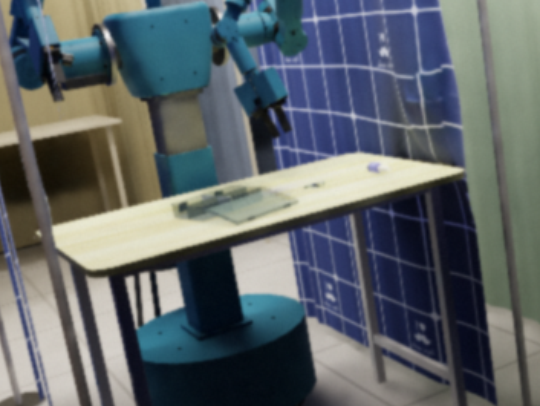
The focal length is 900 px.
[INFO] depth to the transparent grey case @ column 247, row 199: 2.27 metres.
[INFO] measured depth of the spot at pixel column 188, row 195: 2.58 metres.
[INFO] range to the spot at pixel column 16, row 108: 1.81 metres.
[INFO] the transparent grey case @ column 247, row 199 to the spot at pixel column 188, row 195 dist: 0.36 metres.
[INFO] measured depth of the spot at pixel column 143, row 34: 2.52 metres.
